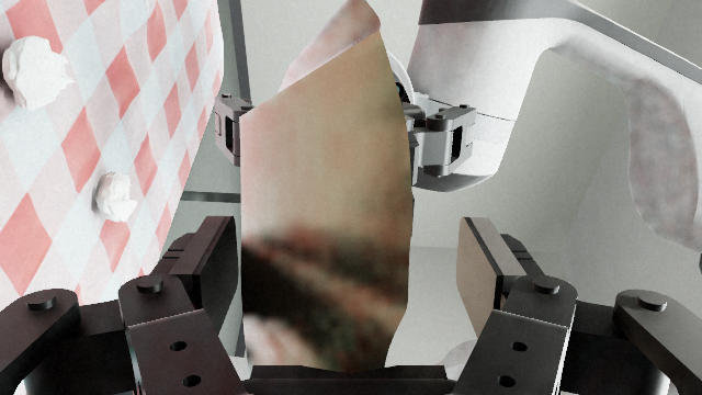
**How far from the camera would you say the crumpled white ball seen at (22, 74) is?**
Estimated at 27cm.

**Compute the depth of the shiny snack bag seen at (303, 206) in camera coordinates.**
The camera is 11cm from the shiny snack bag seen at (303, 206).

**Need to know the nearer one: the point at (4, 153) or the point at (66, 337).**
Closer: the point at (66, 337)

